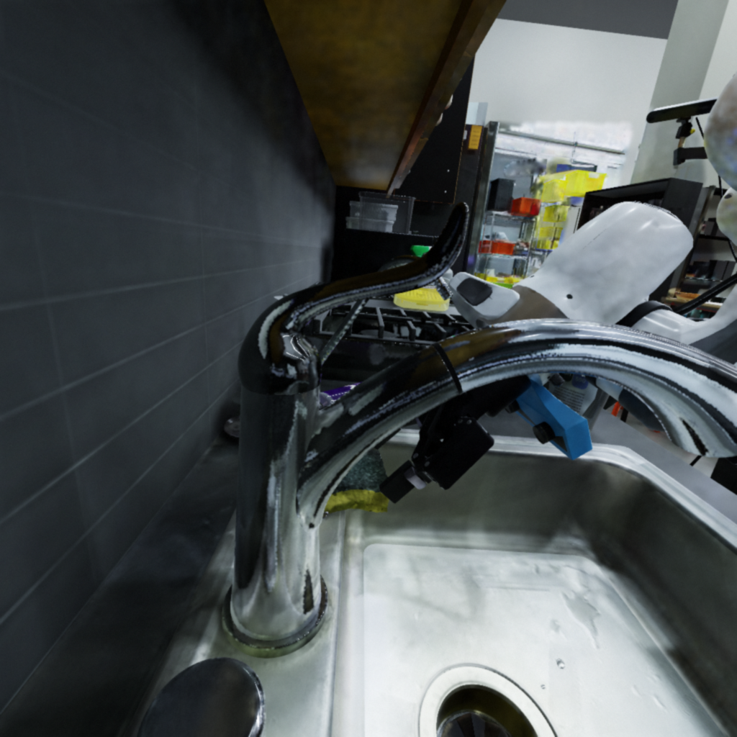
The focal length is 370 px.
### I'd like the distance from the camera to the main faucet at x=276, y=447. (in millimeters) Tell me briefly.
It's about 186 mm away.

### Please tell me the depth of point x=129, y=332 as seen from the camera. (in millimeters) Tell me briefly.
The depth is 259 mm.

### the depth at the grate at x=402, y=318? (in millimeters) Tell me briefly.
That's 788 mm.

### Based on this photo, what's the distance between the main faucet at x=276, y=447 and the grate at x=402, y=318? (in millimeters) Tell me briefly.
Straight line: 631 mm.

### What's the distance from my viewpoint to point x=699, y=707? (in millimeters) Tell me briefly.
Close to 330 mm.

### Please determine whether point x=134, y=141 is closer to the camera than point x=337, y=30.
yes

